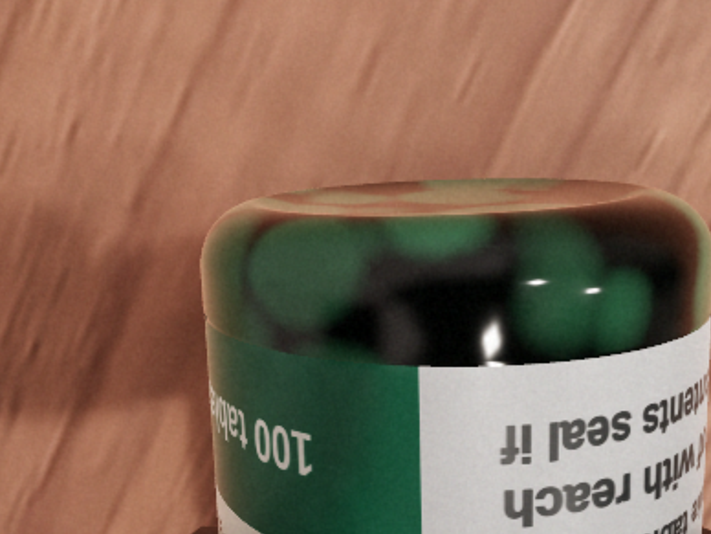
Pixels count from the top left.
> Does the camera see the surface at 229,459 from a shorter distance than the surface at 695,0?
yes
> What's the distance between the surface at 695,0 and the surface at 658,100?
That's roughly 1.6 cm.
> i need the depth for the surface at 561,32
It's roughly 13.7 cm from the lens.
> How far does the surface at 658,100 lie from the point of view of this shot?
14.1 cm.
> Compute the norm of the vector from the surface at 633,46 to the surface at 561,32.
That's roughly 1.2 cm.
